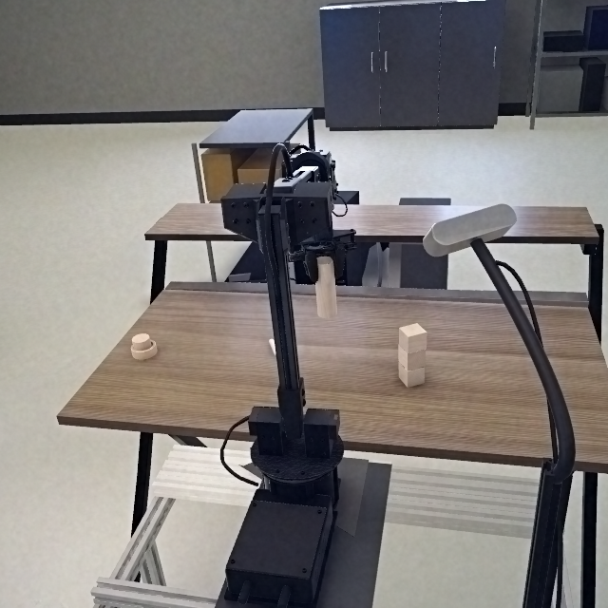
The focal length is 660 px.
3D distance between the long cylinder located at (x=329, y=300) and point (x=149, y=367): 32.5 centimetres
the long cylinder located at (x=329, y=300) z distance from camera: 97.8 centimetres
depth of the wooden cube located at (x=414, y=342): 94.3 centimetres
